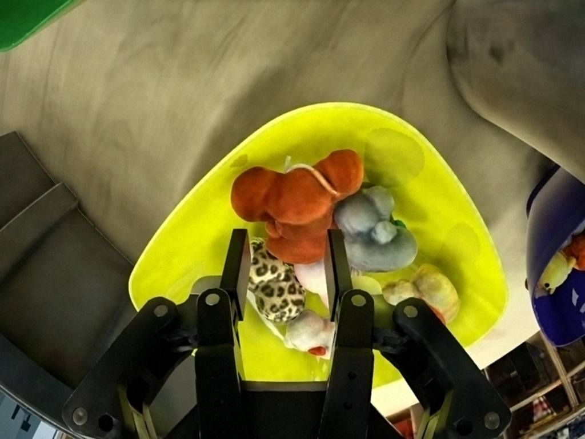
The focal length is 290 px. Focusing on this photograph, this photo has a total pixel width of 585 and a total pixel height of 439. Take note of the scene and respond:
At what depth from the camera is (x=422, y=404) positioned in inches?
3.25

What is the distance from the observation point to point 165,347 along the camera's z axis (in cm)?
10.0

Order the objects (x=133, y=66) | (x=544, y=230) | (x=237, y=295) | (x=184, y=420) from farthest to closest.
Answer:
(x=133, y=66), (x=544, y=230), (x=237, y=295), (x=184, y=420)

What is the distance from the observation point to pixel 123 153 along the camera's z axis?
189mm

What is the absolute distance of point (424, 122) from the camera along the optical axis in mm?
164

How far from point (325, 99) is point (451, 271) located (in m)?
0.144

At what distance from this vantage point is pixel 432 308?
0.153 m

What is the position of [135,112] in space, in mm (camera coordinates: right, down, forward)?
(-110, -75, 171)

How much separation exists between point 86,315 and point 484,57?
12.11 inches

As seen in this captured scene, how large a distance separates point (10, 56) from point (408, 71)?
1.068 feet

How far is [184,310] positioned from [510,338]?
1.390 feet

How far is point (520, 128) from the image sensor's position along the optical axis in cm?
10.1

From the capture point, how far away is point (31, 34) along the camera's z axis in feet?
0.221

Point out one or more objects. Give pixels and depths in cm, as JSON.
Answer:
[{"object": "orange-brown plush animal", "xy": [305, 199], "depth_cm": 12.9}]

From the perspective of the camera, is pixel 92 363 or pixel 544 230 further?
pixel 92 363

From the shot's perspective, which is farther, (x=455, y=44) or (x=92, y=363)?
(x=92, y=363)

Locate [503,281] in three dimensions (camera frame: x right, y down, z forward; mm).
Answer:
(115, 34, 126)

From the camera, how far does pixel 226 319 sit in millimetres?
88
